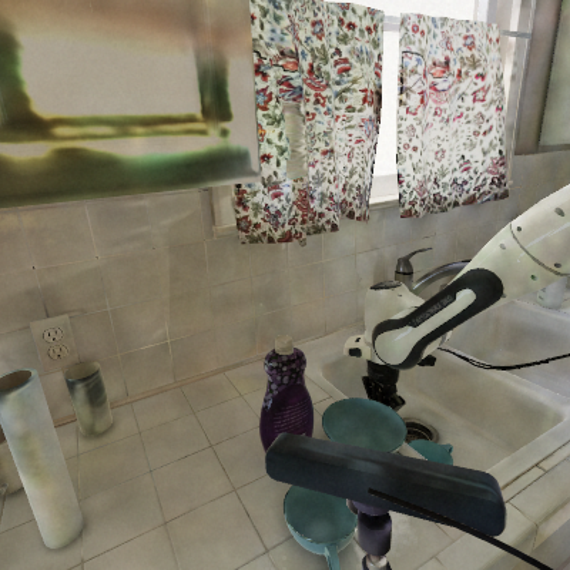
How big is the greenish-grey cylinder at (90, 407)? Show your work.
Real size ≈ 14.7 cm
Edge pixels: (80, 363), (96, 434)
Size in pixels = √((96 − 80)² + (434 − 363)²) = 73 px
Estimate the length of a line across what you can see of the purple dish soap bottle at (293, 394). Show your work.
Real size ≈ 7.4 cm
Edge pixels: (265, 394), (309, 394)
Size in pixels = 309 − 265 = 44 px
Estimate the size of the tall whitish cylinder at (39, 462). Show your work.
Real size ≈ 26.7 cm
Edge pixels: (9, 371), (67, 544)
Size in pixels = √((67 − 9)² + (544 − 371)²) = 182 px
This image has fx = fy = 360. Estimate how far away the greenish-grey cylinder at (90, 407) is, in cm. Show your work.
Depth = focal length × real size / size in pixels = 360 × 14.7 / 73 = 72.5 cm
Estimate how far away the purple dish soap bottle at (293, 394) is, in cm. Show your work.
Depth = focal length × real size / size in pixels = 360 × 7.4 / 44 = 60.5 cm
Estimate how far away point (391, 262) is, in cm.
112.0
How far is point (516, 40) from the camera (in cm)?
110.0
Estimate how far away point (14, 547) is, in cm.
52.6
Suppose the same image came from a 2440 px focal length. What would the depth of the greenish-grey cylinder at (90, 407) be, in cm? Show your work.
Depth = focal length × real size / size in pixels = 2440 × 14.7 / 73 = 491.3 cm
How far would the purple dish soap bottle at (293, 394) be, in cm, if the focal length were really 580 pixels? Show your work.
Depth = focal length × real size / size in pixels = 580 × 7.4 / 44 = 97.5 cm
